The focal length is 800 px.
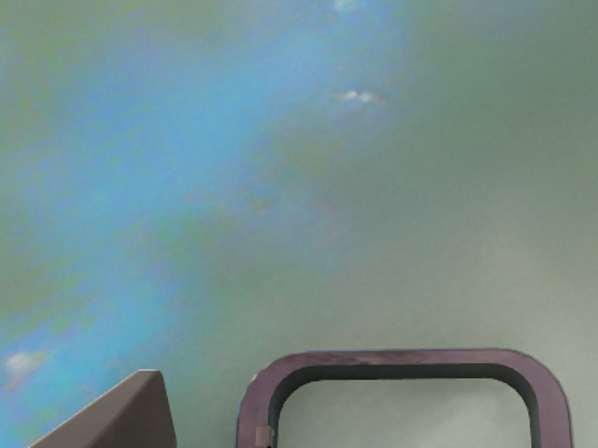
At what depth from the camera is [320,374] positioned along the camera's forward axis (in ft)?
0.422

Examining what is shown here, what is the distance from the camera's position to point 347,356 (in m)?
0.123

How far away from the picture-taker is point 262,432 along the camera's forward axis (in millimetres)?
120

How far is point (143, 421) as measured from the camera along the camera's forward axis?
9.4cm

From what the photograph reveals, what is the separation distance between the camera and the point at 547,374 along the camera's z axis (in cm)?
11.8

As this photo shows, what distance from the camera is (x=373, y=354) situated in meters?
0.123

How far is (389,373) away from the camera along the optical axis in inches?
4.99
